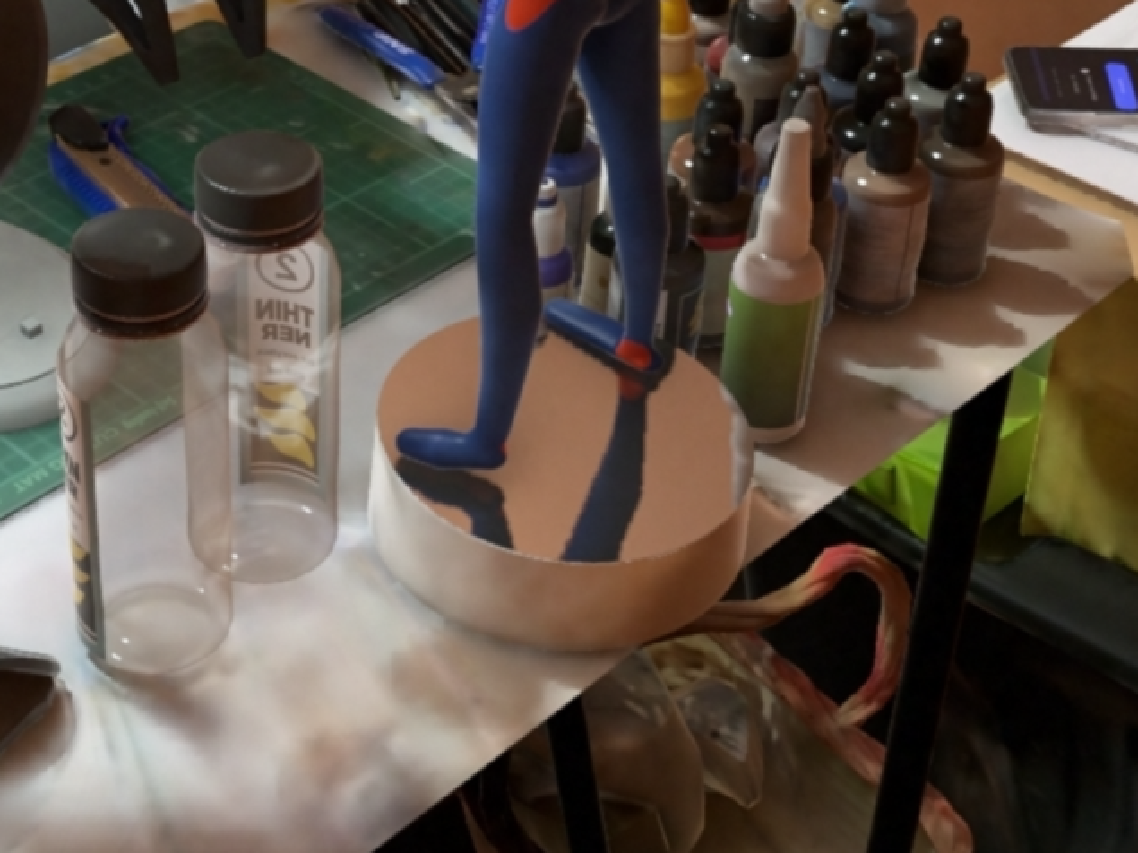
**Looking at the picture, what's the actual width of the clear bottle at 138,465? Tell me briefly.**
It's about 5.1 cm across.

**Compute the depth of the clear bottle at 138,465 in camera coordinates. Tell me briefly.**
Somewhere near 71.3 cm.

